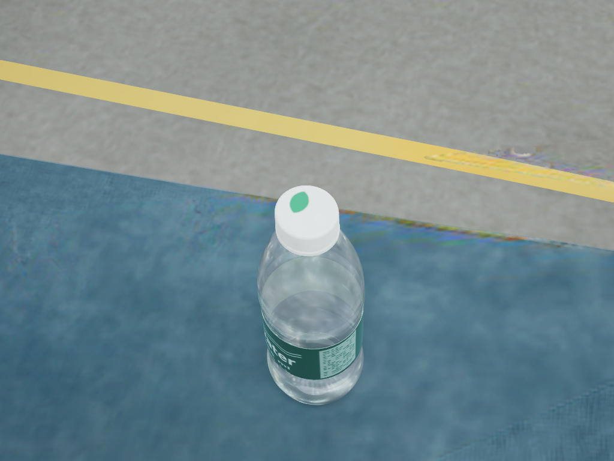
Let me know the depth of the clear water bottle at 306,289.
[a] 0.4 meters
[b] 0.7 meters
Answer: [a]
How far is the spot at pixel 394,102 from me, looking through this camera?
[a] 4.2 meters
[b] 2.7 meters
[c] 1.7 meters
Answer: [c]
Taking depth into account, what's the distance between the spot at pixel 271,56 and the clear water bottle at 306,289?
[a] 2.9 meters
[b] 6.1 meters
[c] 1.4 meters
[d] 12.8 meters
Answer: [c]
what depth is the spot at pixel 236,89 at
[a] 1.7 meters
[b] 5.8 meters
[c] 3.2 meters
Answer: [a]
Where along the depth axis is the spot at pixel 599,221, counting from the camera?
[a] 1.0 meters
[b] 1.6 meters
Answer: [b]
Of the spot at pixel 271,56 and the spot at pixel 325,219, which is a longer way from the camera?
[a] the spot at pixel 325,219
[b] the spot at pixel 271,56
Answer: [b]
how far is the spot at pixel 599,221 from the spot at pixel 325,219 in real life
[a] 2.6 meters
[b] 1.3 meters
[c] 3.6 meters
[d] 1.8 meters
Answer: [b]
